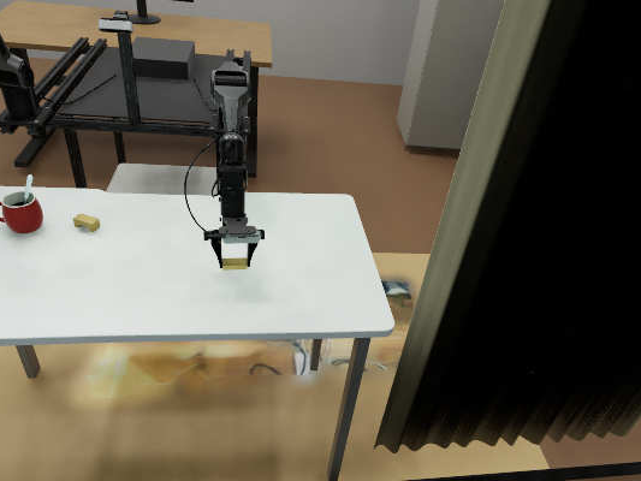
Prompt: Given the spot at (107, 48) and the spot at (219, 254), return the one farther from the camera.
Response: the spot at (107, 48)

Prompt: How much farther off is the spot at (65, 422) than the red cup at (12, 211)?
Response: 0.48 meters

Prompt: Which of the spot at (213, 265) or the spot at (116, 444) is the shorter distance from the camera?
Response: the spot at (213, 265)

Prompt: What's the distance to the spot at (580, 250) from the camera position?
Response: 1.14 meters

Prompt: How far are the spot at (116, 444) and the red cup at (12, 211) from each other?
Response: 0.88 meters

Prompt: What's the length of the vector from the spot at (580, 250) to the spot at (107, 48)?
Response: 1.97 meters

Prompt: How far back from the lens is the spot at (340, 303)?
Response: 1.27 meters

